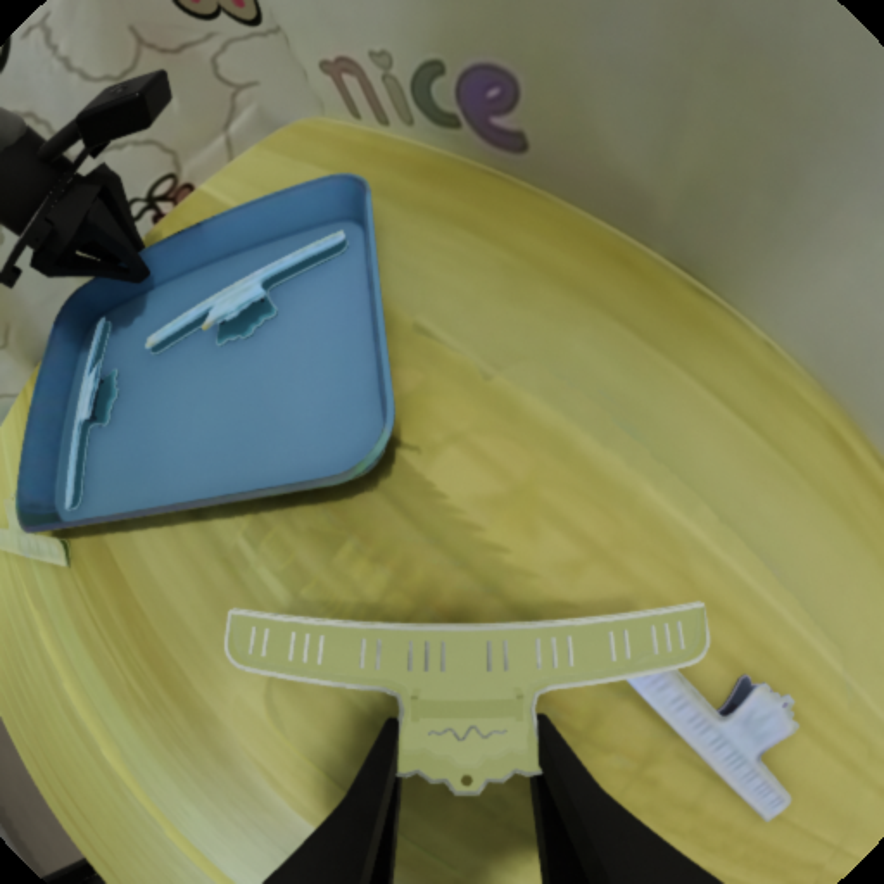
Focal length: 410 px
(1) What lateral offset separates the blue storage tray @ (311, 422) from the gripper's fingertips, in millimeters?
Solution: My estimate is 68 mm left.
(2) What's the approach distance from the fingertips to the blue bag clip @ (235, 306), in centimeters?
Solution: About 14.4 cm, forward only.
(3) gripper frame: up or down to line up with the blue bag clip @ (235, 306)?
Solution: Move up.
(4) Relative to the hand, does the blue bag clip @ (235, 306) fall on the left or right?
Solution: It's left for the blue bag clip @ (235, 306).
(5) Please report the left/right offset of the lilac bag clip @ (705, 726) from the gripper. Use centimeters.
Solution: Estimate: 10.6 cm right.
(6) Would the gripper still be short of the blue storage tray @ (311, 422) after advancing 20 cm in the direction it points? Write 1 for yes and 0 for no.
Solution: 0
